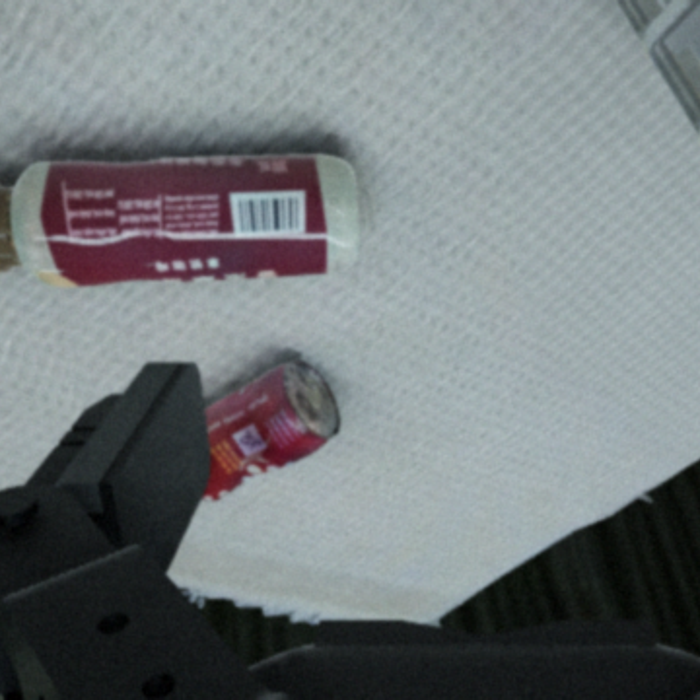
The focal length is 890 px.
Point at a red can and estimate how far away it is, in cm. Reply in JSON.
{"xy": [294, 428], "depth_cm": 48.0}
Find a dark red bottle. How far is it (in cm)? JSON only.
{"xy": [197, 222], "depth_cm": 37.3}
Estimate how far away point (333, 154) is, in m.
0.42
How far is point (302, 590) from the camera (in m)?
0.70
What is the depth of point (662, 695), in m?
0.07
